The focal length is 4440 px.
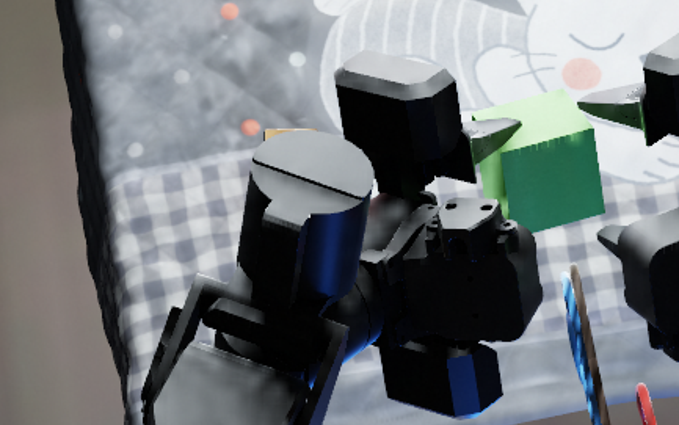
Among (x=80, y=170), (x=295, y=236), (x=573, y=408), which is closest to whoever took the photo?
(x=295, y=236)

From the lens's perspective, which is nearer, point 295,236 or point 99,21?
point 295,236

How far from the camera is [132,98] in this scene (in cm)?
242.5

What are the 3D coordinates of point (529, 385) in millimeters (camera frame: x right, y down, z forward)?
(101, 91, 2350)

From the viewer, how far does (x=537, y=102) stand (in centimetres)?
222.9

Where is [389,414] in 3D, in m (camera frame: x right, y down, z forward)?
(0.027, 0.107, 2.355)

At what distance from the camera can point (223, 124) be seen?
7.923 ft

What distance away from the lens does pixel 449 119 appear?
6.956 ft

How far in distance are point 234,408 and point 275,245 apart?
7.7 cm

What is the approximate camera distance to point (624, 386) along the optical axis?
2.349 meters

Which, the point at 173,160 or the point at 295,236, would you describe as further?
the point at 173,160

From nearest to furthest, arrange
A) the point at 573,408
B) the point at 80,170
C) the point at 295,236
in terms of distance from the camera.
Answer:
1. the point at 295,236
2. the point at 573,408
3. the point at 80,170

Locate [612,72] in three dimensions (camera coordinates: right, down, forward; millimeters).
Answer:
(148, -76, 2406)

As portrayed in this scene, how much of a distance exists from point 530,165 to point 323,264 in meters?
0.189

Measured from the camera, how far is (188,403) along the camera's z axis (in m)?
2.024

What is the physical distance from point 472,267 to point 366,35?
35.1cm

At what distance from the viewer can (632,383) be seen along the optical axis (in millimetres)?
2350

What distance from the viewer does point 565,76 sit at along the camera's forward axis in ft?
7.897

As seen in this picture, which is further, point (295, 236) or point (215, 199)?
point (215, 199)

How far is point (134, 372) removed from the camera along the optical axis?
2.374m

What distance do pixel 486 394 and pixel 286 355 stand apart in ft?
0.549

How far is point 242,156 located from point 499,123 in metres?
0.244

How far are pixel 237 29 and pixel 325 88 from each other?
0.060 metres
